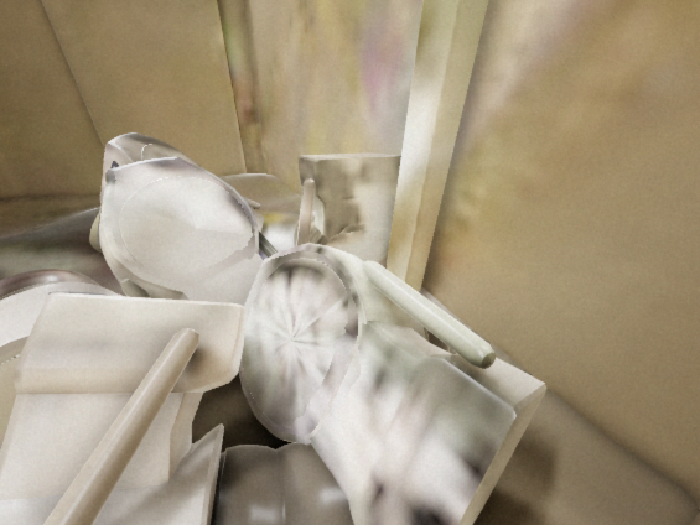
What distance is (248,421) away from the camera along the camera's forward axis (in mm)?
166

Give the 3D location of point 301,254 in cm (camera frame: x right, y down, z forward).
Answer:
(-2.8, -0.5, 15.9)

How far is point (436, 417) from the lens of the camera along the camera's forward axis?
0.10 m

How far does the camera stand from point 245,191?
0.47m

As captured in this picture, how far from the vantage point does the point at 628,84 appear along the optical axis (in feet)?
0.42

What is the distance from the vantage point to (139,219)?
0.18 meters

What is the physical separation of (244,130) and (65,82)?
0.24 metres

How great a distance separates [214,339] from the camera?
108 millimetres

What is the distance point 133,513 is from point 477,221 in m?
0.23

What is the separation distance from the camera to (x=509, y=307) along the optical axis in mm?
207

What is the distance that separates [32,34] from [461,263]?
1.858 ft

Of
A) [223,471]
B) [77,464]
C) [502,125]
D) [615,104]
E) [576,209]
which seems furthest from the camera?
[502,125]

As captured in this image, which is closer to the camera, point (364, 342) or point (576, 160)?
point (364, 342)

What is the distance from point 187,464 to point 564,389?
0.22m

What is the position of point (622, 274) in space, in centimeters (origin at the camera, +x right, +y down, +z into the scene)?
(13.6, 0.6, 14.8)

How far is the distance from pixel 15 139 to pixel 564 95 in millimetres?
611

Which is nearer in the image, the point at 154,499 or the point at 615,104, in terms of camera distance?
the point at 154,499

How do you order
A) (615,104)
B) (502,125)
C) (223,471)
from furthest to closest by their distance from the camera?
(502,125)
(615,104)
(223,471)

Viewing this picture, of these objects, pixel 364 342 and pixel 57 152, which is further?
pixel 57 152

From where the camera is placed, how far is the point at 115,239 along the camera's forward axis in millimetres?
172

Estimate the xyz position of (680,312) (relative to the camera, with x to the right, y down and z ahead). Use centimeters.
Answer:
(14.9, 2.3, 13.4)

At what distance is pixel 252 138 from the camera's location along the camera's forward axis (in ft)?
1.77

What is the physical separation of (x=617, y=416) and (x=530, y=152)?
15.9cm
